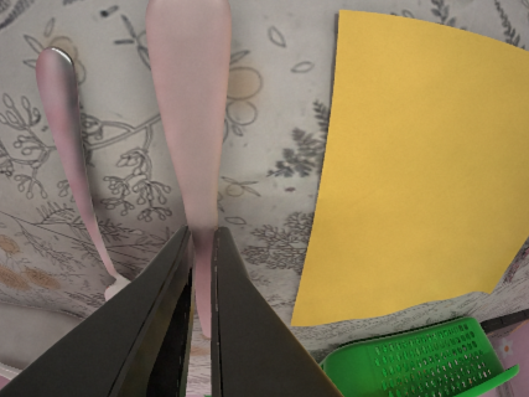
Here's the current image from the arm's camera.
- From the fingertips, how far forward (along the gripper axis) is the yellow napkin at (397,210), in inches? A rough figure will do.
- 1 inch
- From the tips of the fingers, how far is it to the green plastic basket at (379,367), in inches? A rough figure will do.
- 9 inches
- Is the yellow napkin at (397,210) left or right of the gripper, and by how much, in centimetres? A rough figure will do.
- 9 centimetres to the right
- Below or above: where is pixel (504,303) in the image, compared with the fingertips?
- below
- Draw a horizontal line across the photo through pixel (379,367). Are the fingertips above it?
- yes
